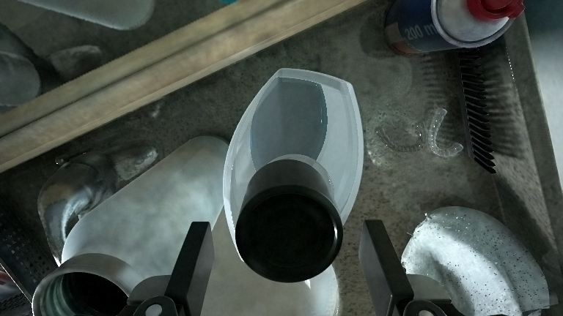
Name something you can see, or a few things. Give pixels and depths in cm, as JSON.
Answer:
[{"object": "black comb", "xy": [472, 130], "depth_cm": 34.3}, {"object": "tap", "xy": [59, 189], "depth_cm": 30.2}, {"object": "clear aligner", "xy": [437, 118], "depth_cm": 36.2}]

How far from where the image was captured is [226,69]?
35.8 cm

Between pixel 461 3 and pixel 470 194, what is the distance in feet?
0.85

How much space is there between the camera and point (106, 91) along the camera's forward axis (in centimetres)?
22.6

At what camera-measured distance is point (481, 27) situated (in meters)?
0.22

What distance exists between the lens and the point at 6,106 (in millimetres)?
164

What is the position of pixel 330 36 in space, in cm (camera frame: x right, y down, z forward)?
(5.4, -13.4, 34.8)

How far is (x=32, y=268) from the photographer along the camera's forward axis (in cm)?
39.1

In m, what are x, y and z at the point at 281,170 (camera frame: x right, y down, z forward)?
(0.000, 0.005, 0.134)

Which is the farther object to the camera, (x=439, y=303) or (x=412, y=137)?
(x=412, y=137)

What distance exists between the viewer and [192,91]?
36.4cm

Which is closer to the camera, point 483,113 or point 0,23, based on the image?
point 0,23

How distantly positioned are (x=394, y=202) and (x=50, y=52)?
14.69 inches

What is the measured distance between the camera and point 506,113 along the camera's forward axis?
1.030 feet

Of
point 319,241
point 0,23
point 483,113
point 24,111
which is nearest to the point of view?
point 0,23

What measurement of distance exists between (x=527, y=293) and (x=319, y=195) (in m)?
0.35

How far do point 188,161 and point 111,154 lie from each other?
16.0 cm

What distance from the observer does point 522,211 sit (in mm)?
361
